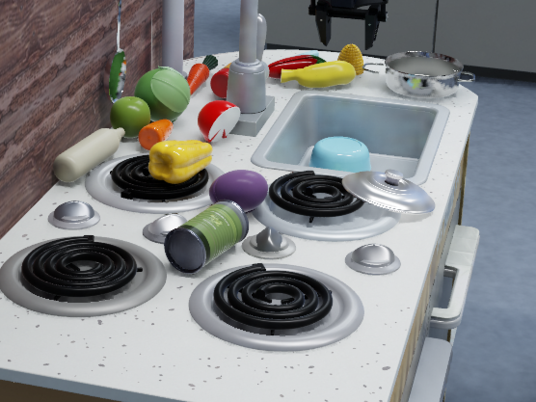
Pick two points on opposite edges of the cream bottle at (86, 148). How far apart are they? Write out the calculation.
True size ≈ 3.1 cm
Edge pixels: (81, 140), (98, 165)
Size in the image = √((98 − 81)² + (165 − 140)²) = 30 px
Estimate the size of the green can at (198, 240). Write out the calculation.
True size ≈ 8.8 cm
Edge pixels: (169, 261), (242, 210)
Size in the image = √((242 − 169)² + (261 − 210)²) = 89 px
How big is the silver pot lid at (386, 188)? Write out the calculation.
True size ≈ 9.5 cm
Edge pixels: (346, 175), (435, 205)
Size in the image = √((435 − 346)² + (205 − 175)²) = 94 px
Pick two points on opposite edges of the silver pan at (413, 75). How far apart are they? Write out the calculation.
True size ≈ 11.2 cm
Edge pixels: (386, 74), (474, 74)
Size in the image = 474 − 386 = 88 px
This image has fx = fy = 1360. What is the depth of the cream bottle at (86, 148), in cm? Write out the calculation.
Depth = focal length × true size ÷ size in the image = 1360 × 3.1 ÷ 30 = 140.5 cm
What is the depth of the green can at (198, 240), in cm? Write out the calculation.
Depth = focal length × true size ÷ size in the image = 1360 × 8.8 ÷ 89 = 134.5 cm
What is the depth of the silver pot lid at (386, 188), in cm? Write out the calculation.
Depth = focal length × true size ÷ size in the image = 1360 × 9.5 ÷ 94 = 137.4 cm
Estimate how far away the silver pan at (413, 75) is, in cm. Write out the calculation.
Depth = focal length × true size ÷ size in the image = 1360 × 11.2 ÷ 88 = 173.1 cm
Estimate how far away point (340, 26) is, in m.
3.350
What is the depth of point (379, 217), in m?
1.363
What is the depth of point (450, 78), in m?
1.690
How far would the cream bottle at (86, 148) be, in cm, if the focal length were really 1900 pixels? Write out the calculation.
Depth = focal length × true size ÷ size in the image = 1900 × 3.1 ÷ 30 = 196.3 cm
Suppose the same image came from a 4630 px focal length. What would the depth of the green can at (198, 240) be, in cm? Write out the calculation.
Depth = focal length × true size ÷ size in the image = 4630 × 8.8 ÷ 89 = 457.8 cm
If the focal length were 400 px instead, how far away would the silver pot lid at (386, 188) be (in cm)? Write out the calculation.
Depth = focal length × true size ÷ size in the image = 400 × 9.5 ÷ 94 = 40.4 cm
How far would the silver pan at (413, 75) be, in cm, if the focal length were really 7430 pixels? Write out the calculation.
Depth = focal length × true size ÷ size in the image = 7430 × 11.2 ÷ 88 = 945.6 cm
